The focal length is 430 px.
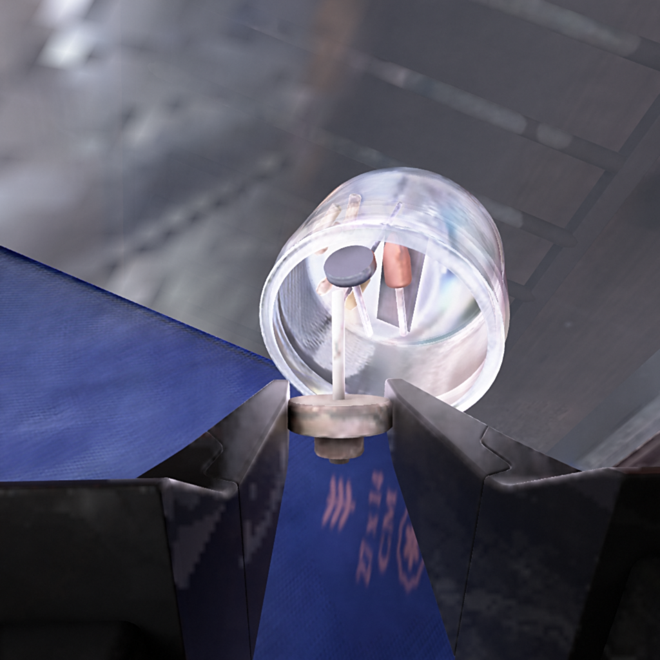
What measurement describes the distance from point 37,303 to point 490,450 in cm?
20.7

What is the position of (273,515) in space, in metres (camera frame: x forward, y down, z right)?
(0.085, 0.037, -0.011)

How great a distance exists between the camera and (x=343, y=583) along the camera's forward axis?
14.3cm

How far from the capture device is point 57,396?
0.542ft

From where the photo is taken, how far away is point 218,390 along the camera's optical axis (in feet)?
0.619

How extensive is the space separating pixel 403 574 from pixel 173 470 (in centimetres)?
12.1

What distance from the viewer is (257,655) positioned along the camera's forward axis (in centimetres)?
12.2

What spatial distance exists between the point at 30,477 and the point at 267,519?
107 mm

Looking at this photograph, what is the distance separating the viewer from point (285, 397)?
0.309 feet

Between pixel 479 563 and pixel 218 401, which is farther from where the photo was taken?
pixel 218 401

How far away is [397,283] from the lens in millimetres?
155

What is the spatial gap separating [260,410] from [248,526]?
24mm

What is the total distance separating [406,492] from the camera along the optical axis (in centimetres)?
9.3

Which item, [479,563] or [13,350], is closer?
[479,563]

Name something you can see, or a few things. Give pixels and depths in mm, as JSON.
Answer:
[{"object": "grey wheel", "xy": [356, 260], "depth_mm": 153}, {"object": "white polishing wheel", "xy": [343, 432], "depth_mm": 91}]

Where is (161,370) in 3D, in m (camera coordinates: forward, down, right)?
(0.188, 0.018, -0.074)

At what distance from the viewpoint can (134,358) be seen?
0.620ft

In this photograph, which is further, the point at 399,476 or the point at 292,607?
the point at 292,607
